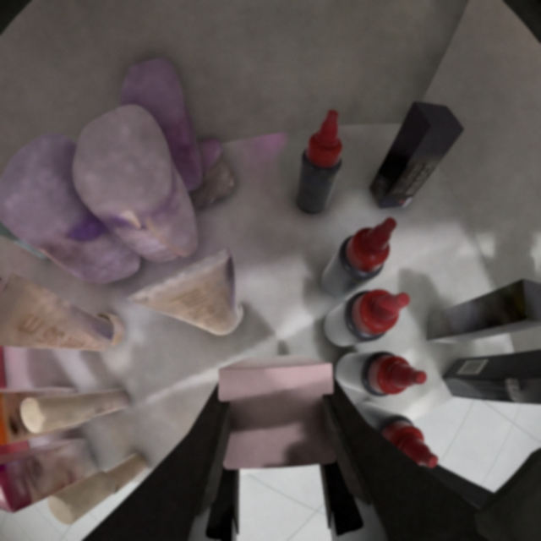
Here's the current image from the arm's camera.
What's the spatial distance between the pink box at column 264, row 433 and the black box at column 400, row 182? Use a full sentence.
The actual distance between the pink box at column 264, row 433 and the black box at column 400, row 182 is close to 200 millimeters.
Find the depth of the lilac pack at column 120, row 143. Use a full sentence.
The distance between the lens and the lilac pack at column 120, row 143 is 98 millimeters.
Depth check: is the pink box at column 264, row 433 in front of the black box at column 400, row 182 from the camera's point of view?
yes
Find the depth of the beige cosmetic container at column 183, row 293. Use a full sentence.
From where the picture was taken, the beige cosmetic container at column 183, row 293 is about 101 millimeters away.
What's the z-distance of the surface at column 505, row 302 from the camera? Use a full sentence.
The surface at column 505, row 302 lies at roughly 111 millimeters from the camera.
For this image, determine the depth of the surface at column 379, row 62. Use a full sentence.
The surface at column 379, row 62 lies at roughly 188 millimeters from the camera.
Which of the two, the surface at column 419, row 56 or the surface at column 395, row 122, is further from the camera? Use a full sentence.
Ranking the surface at column 419, row 56 and the surface at column 395, row 122 by depth, the farther comes out as the surface at column 395, row 122.
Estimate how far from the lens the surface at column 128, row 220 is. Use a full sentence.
The surface at column 128, row 220 sits 133 millimeters from the camera.
